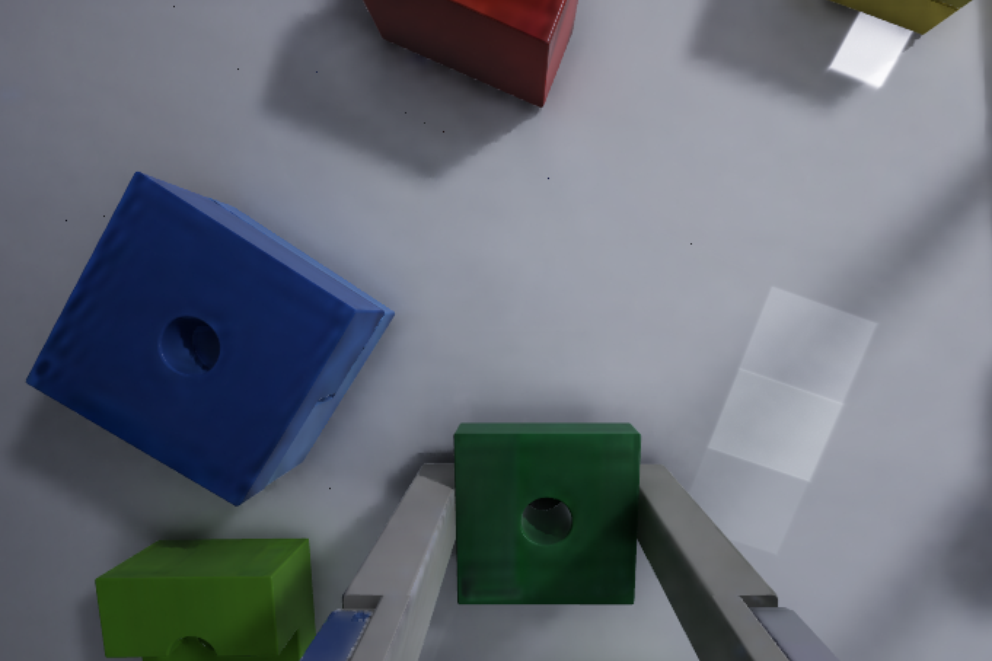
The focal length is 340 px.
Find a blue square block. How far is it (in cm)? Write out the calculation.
Location: (268, 358)
Edges: (138, 449), (264, 234)
Apparent size = √((264 − 138)² + (449 − 234)²) = 249 px
Physical size ≈ 7.2 cm
Distance = focal length × physical size ÷ apparent size = 340 × 7.2 ÷ 249 = 9.8 cm
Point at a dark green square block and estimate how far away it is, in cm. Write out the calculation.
Location: (597, 537)
Edges: (456, 513), (637, 513)
Apparent size = 637 − 456 = 181 px
Physical size ≈ 5.9 cm
Distance = focal length × physical size ÷ apparent size = 340 × 5.9 ÷ 181 = 11.1 cm
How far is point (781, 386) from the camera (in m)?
0.128
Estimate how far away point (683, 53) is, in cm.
11.7
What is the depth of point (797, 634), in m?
0.060
